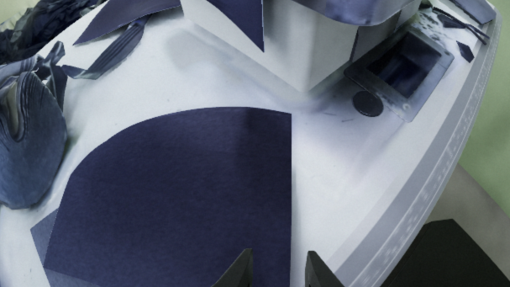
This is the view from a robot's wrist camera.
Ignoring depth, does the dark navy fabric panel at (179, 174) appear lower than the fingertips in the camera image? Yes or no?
no

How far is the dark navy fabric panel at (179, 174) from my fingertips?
approximately 3 inches

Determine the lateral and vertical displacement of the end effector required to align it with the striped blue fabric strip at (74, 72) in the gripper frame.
left: 8 inches; up: 4 inches

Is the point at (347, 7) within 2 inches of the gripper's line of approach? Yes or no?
no

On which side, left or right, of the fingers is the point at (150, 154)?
left

